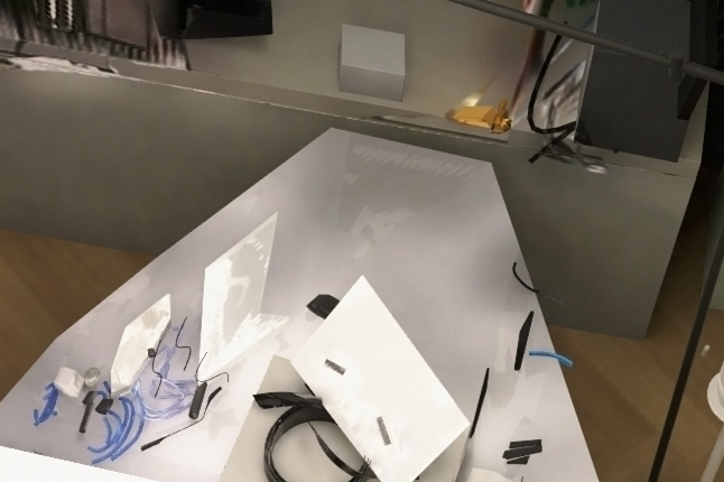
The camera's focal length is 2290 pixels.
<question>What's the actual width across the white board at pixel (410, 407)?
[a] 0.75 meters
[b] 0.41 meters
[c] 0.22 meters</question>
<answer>c</answer>
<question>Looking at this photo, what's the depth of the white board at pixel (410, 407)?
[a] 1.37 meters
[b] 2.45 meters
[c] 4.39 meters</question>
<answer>c</answer>
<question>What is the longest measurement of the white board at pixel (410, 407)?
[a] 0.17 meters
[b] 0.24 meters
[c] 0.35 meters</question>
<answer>c</answer>
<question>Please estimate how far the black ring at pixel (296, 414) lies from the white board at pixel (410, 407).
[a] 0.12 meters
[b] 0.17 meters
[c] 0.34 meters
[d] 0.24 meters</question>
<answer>d</answer>
